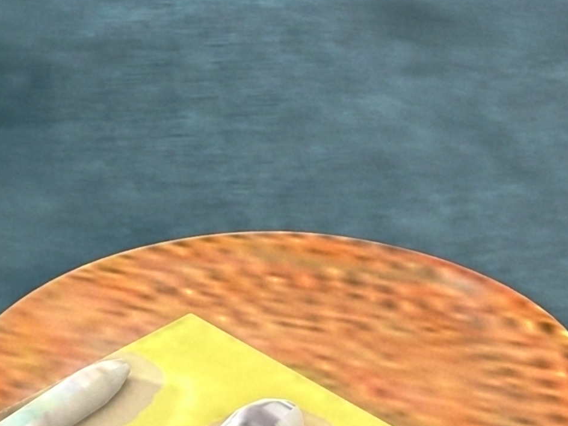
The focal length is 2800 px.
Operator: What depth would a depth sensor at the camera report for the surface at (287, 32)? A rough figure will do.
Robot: 32 inches
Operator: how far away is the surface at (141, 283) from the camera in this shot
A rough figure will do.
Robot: 27 inches
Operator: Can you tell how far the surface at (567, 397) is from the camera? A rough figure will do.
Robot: 26 inches
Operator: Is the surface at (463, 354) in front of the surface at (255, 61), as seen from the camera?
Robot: yep
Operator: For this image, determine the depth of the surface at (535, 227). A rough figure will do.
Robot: 29 inches
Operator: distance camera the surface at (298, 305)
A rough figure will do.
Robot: 27 inches
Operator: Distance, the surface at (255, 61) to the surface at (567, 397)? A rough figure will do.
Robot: 7 inches
